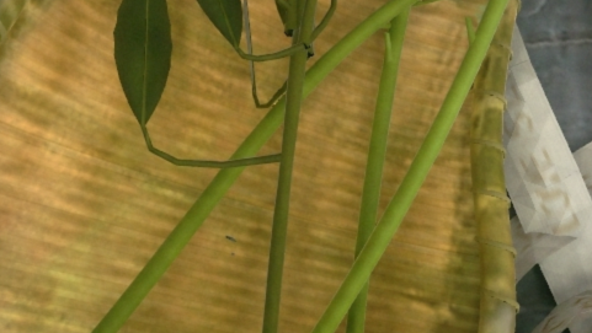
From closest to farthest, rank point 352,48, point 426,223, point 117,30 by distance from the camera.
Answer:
point 117,30, point 352,48, point 426,223

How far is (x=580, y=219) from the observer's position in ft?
0.82

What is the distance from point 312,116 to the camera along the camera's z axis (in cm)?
24.7

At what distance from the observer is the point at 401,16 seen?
0.743ft

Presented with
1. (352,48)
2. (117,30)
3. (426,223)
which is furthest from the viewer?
(426,223)

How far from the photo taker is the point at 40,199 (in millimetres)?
220

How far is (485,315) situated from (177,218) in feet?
0.31

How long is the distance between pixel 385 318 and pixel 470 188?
0.05 m

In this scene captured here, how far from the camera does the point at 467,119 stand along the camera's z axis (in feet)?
0.79

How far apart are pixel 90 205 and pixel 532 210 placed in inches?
5.51

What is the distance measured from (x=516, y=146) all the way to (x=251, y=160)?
11.6cm

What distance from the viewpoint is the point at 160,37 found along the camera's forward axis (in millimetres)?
171

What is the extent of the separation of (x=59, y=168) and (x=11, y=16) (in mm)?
47

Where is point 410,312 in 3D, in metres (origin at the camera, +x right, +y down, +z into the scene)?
(0.034, 0.044, 0.232)

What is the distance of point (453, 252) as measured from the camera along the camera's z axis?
231mm

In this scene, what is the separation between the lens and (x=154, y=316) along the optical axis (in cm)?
23.0

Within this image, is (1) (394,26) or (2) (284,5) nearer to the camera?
(2) (284,5)

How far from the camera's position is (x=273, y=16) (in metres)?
0.24

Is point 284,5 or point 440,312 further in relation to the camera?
point 440,312

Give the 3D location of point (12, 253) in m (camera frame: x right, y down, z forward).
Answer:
(-0.080, 0.025, 0.217)

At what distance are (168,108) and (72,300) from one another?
0.06 m

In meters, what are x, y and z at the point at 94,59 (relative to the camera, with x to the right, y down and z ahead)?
(-0.060, -0.032, 0.226)
